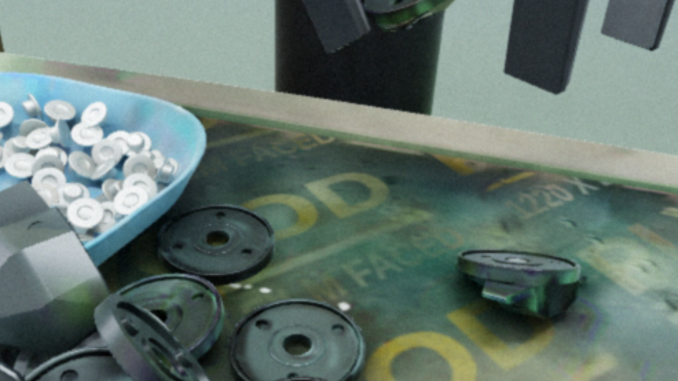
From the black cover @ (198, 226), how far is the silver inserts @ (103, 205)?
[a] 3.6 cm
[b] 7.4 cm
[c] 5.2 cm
[a] 3.6 cm
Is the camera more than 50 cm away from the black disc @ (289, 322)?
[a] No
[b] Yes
[a] No
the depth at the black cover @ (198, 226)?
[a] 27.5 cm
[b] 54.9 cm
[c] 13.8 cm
[a] 27.5 cm
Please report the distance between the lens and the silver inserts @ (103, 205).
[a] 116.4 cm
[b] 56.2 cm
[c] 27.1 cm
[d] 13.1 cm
[c] 27.1 cm
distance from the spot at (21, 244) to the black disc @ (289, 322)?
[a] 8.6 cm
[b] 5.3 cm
[a] 8.6 cm
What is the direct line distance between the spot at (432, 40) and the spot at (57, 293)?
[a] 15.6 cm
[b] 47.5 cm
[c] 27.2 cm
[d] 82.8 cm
[b] 47.5 cm
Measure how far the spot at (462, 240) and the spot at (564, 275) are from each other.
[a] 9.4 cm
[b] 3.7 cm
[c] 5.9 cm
[c] 5.9 cm
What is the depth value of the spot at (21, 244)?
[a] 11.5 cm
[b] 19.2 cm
[b] 19.2 cm
